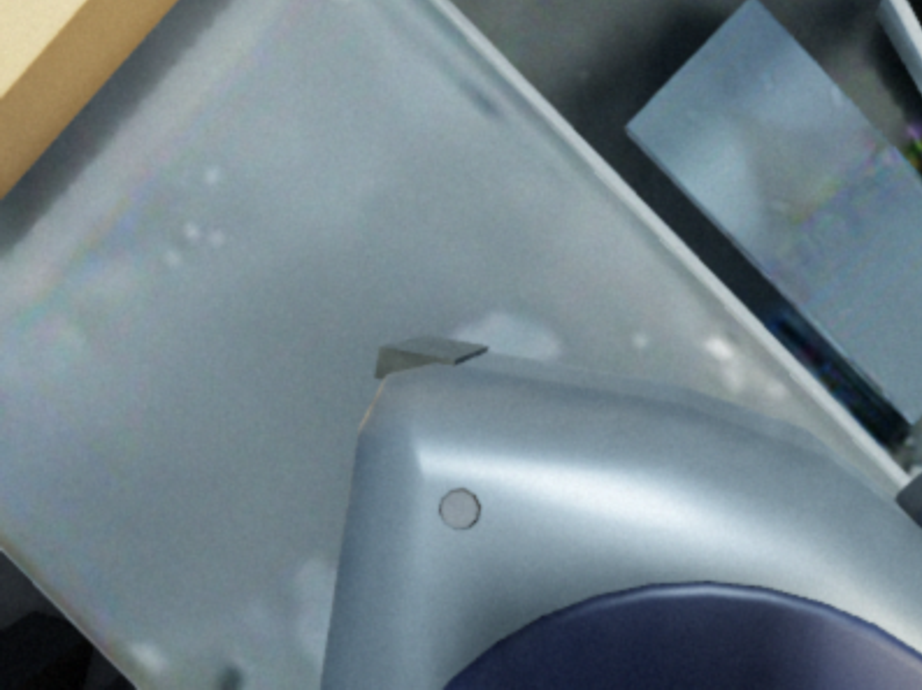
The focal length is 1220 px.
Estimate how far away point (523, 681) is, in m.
0.086
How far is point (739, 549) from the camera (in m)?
0.085
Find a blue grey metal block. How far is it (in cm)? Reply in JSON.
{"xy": [913, 319], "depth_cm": 39.5}
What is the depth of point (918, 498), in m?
0.099
